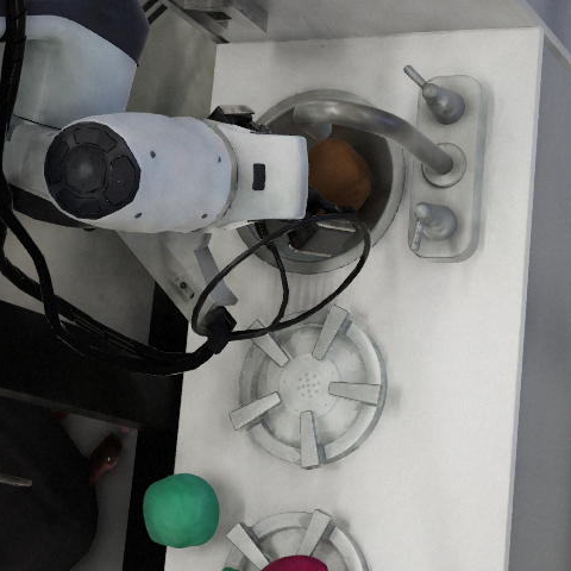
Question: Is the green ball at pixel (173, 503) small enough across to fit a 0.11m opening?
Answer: Yes.

